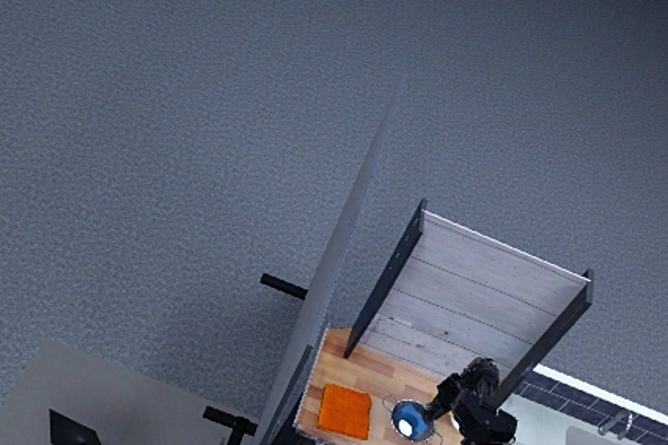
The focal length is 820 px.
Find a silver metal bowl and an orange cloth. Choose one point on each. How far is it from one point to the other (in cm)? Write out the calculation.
Silver metal bowl: pixel (404, 430), depth: about 163.0 cm
Orange cloth: pixel (338, 415), depth: about 163.0 cm
Difference across the image: about 13.4 cm
Depth difference = 163.0 - 163.0 = 0.0 cm
Total distance = sqrt(difference across the image^2 + depth difference^2) = sqrt(13.4^2 + 0.0^2) = 13.4 cm
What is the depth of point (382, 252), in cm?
279.4
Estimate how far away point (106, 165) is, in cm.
261.8
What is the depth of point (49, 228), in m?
2.412
